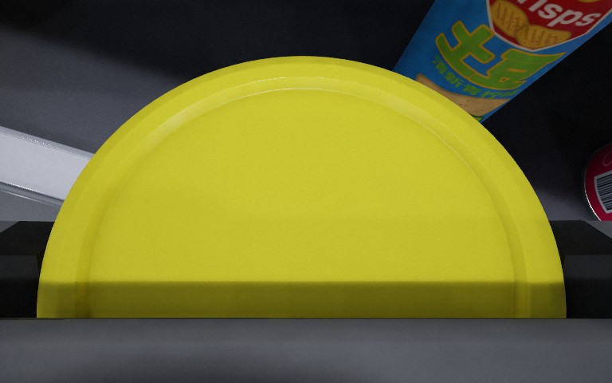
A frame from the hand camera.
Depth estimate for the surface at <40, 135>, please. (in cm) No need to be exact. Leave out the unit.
34
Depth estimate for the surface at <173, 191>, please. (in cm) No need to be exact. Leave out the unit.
8
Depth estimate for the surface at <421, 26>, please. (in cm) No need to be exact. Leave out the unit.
29
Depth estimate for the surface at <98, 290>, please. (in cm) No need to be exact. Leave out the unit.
7
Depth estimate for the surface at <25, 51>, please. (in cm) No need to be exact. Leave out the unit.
35
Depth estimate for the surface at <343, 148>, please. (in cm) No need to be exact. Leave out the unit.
8
